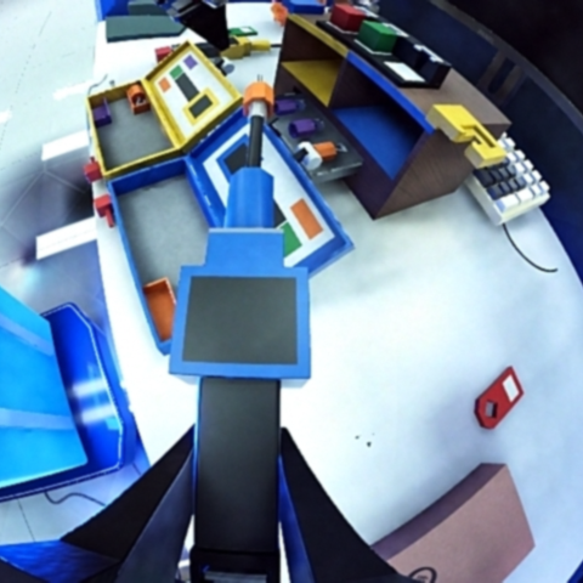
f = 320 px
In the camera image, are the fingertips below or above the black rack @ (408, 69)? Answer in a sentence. The fingertips appear below the black rack @ (408, 69) in the camera image.
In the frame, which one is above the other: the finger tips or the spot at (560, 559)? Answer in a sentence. In the frame, the finger tips are above the spot at (560, 559).
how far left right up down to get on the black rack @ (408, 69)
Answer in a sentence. The offset is 12.6 cm right and 18.3 cm up.
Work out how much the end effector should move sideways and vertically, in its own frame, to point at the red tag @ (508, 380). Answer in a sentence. To line the gripper up with the red tag @ (508, 380) in its own frame, it should move 23.8 cm right and 8.6 cm down.
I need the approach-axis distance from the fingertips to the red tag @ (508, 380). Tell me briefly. 12.2 cm or so.
